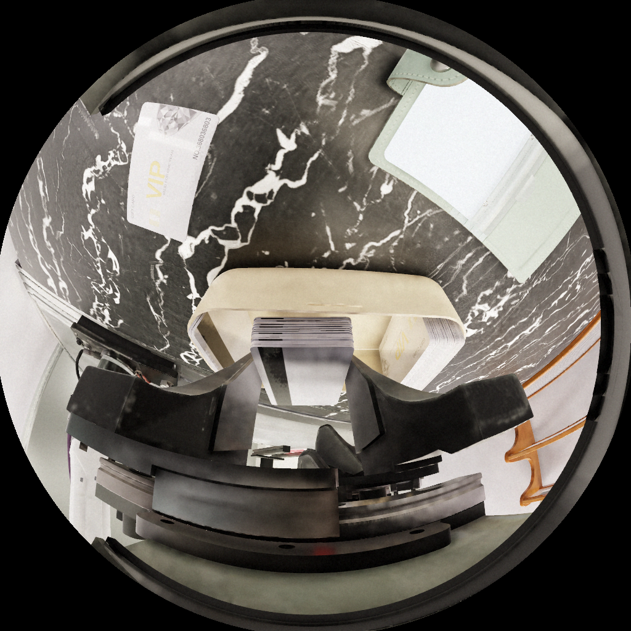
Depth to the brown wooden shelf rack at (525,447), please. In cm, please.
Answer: It's roughly 30.5 cm from the lens.
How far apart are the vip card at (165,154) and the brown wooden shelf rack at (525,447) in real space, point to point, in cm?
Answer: Roughly 78.1 cm in a straight line.
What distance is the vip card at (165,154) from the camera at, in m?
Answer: I'd say 0.080 m.
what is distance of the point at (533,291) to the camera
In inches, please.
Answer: The depth is 5.6 in.
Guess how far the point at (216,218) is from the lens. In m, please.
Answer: 0.116 m, roughly.
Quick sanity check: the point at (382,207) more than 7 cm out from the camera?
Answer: Yes
